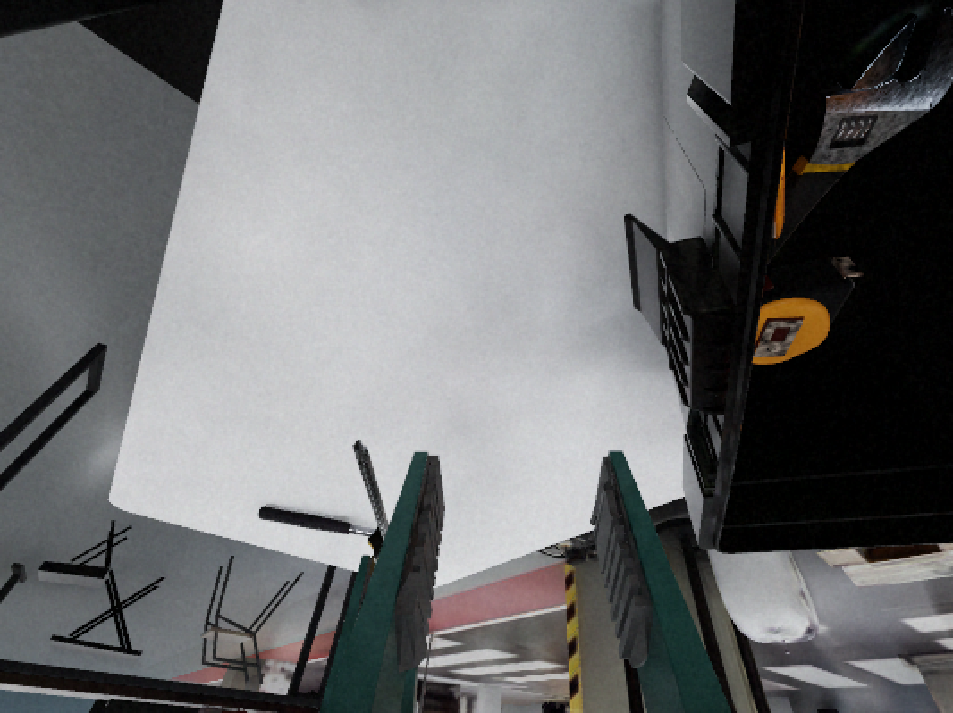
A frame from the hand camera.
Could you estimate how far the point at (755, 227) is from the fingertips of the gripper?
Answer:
3.9 in
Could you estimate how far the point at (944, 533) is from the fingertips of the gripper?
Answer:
11.5 in
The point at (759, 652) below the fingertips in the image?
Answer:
yes
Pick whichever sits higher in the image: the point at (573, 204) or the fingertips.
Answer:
the point at (573, 204)
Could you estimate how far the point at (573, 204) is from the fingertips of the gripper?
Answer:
7.7 in
